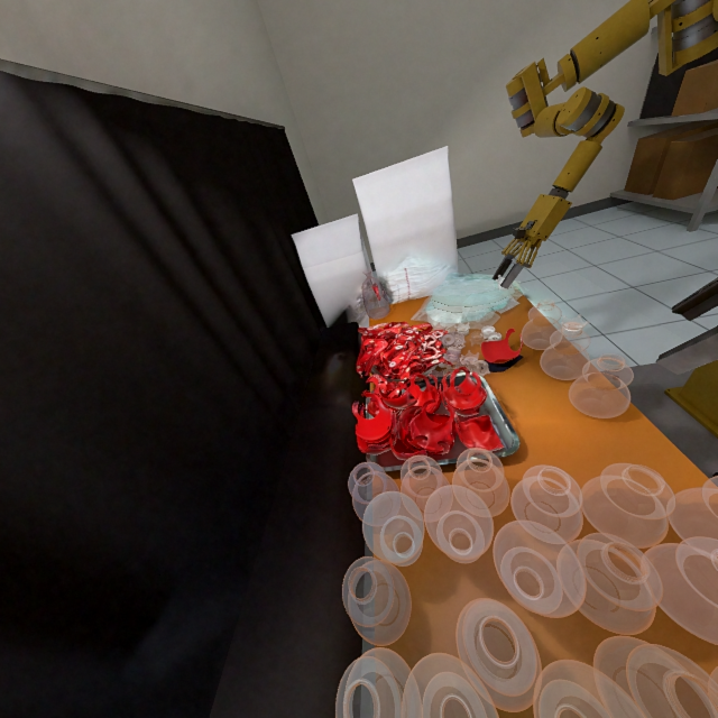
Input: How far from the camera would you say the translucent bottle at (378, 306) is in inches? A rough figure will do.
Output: The translucent bottle at (378, 306) sits about 44 inches away.
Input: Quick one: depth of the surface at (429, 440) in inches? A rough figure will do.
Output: Roughly 24 inches from the viewpoint.
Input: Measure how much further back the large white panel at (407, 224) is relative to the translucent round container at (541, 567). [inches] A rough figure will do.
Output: by 28 inches
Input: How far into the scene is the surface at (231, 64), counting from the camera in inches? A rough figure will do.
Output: I'd say 42 inches.
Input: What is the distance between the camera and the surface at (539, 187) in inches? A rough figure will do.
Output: Roughly 79 inches from the viewpoint.
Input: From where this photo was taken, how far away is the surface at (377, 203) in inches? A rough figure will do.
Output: The depth is 41 inches.
